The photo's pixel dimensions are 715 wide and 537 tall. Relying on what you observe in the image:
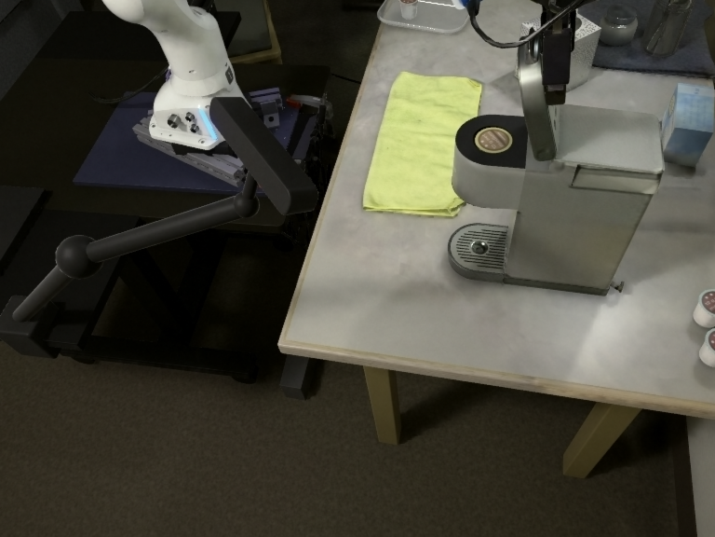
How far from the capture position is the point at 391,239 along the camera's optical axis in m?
1.062

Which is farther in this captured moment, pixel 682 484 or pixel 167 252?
pixel 167 252

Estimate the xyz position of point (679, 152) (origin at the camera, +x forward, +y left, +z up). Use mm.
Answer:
(1073, -602, 217)

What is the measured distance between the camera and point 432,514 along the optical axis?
148.9 cm

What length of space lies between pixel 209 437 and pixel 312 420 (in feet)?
0.999

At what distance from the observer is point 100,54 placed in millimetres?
1543

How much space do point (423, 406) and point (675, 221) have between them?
2.892 feet

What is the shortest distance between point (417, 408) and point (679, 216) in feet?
2.938

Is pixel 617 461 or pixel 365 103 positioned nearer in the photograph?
pixel 365 103

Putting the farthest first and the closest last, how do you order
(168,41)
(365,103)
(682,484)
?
(682,484) > (365,103) > (168,41)

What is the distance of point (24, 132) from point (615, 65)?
138.3 centimetres

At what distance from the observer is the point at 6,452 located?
1.703 meters

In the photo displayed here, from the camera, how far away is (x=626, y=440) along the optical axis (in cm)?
154.6

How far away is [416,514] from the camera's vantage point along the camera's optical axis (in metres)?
1.493

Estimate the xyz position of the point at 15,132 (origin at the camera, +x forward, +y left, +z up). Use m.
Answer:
(1.387, 0.827, 0.328)

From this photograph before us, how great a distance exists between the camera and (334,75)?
2.560 metres

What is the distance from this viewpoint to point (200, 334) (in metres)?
1.869

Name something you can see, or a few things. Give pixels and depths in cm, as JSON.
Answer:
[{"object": "gray coffee maker", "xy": [581, 199], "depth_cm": 77.8}, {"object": "cup", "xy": [487, 137], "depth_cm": 79.3}, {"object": "small jar", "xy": [622, 37], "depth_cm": 128.2}, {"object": "coffee maker drip tray", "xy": [473, 240], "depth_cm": 100.4}]
